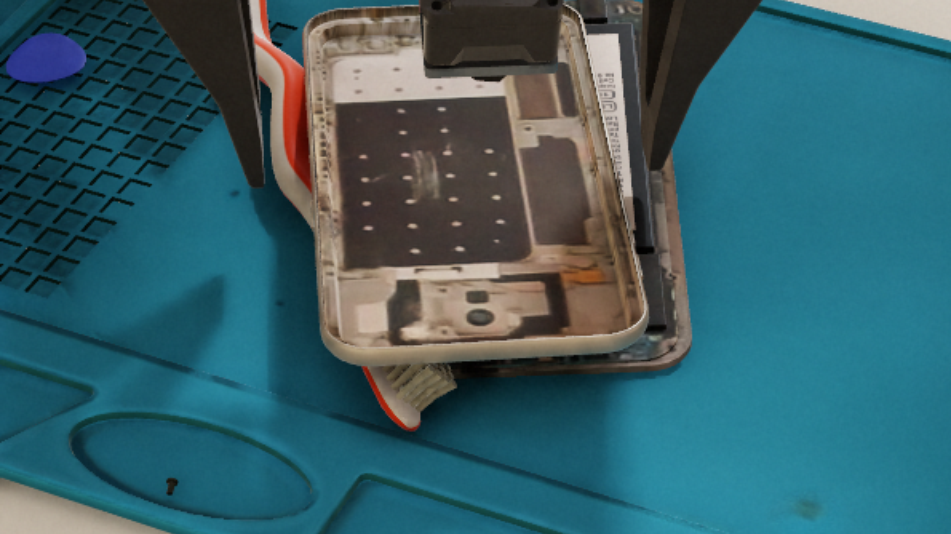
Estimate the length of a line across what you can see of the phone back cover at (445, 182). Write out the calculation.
Real size ≈ 7.1 cm
Opposite edges: (312, 190), (618, 172)
Size in the image = √((618 - 312)² + (190 - 172)²) = 307 px
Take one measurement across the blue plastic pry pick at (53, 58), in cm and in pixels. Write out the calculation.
Real size ≈ 2.0 cm
Opposite edges: (9, 58), (85, 58)
Size in the image = 85 - 9 = 76 px
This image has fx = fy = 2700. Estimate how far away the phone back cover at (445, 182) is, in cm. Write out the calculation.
Depth = focal length · real size / size in the image = 2700 · 7.1 / 307 = 62.4 cm
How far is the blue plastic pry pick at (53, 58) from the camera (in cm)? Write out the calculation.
Depth = focal length · real size / size in the image = 2700 · 2.0 / 76 = 71.1 cm
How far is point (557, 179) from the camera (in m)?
0.64
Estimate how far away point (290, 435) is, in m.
0.59
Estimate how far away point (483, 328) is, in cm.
58.8
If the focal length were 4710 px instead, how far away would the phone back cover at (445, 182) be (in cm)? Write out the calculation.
Depth = focal length · real size / size in the image = 4710 · 7.1 / 307 = 108.9 cm
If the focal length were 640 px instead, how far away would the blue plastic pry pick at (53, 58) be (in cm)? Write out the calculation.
Depth = focal length · real size / size in the image = 640 · 2.0 / 76 = 16.8 cm
